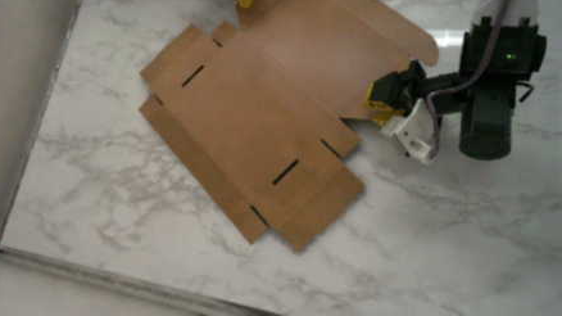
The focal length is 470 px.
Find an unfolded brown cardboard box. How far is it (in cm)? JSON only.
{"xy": [334, 57], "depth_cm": 82.7}
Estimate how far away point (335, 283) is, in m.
0.712
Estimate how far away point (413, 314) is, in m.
0.663
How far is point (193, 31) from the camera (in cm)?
94.8
